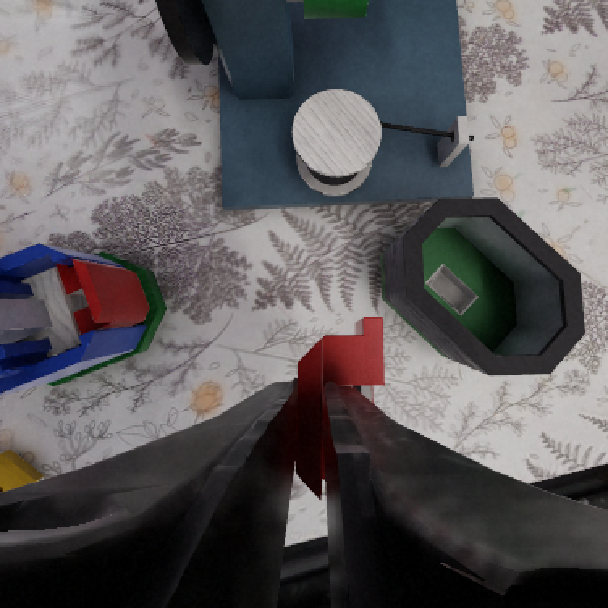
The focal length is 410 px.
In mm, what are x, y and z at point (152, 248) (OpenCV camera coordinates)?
(-101, -39, 283)

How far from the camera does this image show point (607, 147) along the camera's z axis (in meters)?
0.270

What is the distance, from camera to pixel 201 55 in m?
0.194

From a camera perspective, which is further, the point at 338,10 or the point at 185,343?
the point at 185,343

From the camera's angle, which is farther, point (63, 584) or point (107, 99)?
point (107, 99)

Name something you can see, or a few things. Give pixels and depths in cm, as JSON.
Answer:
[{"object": "octagonal container", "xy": [495, 319], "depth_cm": 25.9}]

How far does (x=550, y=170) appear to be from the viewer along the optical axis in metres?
0.272

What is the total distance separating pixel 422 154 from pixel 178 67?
0.597 ft

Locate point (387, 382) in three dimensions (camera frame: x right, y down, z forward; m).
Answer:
(0.056, 0.050, 0.276)

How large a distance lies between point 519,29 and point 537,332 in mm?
221

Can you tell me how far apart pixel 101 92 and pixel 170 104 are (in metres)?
0.049

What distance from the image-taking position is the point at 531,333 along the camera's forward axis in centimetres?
23.3

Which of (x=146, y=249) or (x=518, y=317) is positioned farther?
(x=146, y=249)

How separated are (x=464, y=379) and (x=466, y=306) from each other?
5.0 centimetres

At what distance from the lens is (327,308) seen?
27.8 cm

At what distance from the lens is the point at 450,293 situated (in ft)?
0.890

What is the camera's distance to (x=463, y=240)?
260 mm

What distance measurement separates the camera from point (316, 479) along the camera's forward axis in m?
0.094
